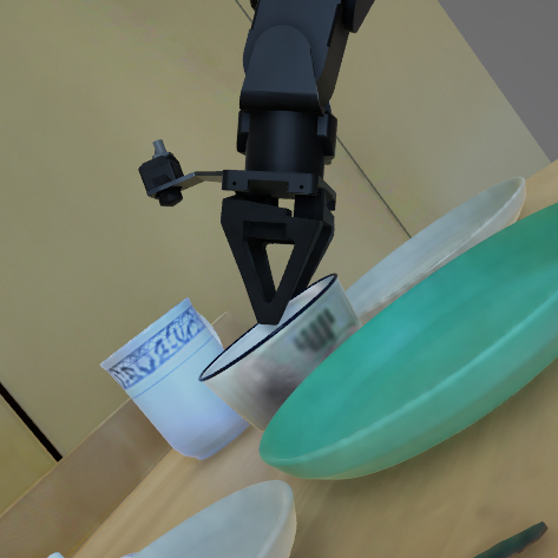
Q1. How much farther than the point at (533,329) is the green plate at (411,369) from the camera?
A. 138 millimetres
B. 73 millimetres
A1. A.

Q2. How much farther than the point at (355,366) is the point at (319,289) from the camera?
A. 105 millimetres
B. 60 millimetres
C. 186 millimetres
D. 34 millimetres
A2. A.

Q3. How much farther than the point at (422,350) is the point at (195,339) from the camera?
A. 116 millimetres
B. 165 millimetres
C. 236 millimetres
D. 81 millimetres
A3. B.

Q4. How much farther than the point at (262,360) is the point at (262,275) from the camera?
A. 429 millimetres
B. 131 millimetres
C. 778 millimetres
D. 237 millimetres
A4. B.

